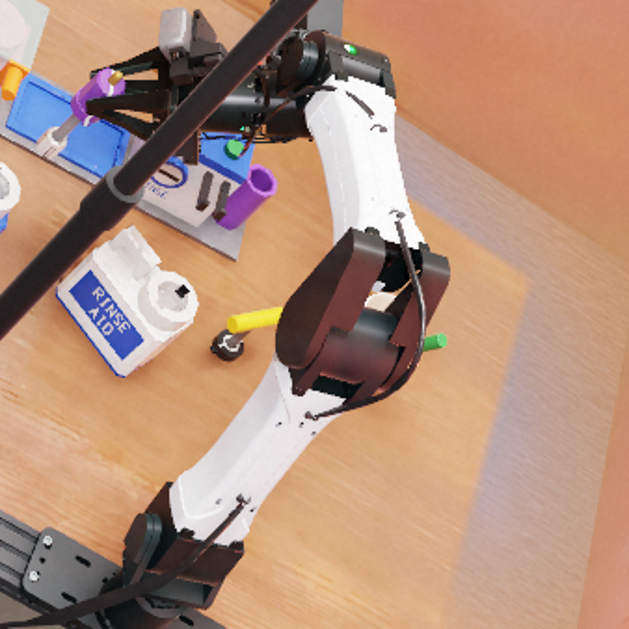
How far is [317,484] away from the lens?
2.259m

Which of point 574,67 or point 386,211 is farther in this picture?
point 574,67

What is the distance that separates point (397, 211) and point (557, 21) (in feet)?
2.301

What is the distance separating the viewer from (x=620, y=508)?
7.923ft

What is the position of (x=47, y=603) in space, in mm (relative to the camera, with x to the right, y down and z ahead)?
(-231, 250, 1989)

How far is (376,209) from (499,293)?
29.88 inches

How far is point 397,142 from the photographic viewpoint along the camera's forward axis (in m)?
2.562

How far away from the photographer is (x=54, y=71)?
232.4cm

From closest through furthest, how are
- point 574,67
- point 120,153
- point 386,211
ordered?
1. point 386,211
2. point 120,153
3. point 574,67

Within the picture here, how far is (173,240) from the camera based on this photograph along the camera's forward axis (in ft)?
7.564

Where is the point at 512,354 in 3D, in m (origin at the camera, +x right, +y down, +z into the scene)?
(0.216, 0.043, 2.502)

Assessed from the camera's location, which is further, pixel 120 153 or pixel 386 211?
pixel 120 153

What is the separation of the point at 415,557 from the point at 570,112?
55.1 cm

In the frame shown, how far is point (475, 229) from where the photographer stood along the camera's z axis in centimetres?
256.5

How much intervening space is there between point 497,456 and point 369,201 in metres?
0.675

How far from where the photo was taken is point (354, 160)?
6.012 feet

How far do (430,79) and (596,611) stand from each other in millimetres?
613

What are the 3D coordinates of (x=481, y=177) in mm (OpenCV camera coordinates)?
(190, -156, 2612)

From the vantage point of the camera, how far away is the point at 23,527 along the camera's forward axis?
6.623 ft

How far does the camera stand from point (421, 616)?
2253 millimetres

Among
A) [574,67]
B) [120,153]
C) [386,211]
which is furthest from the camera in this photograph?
[574,67]

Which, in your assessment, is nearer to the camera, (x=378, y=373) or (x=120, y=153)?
(x=378, y=373)

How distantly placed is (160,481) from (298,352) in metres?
0.413
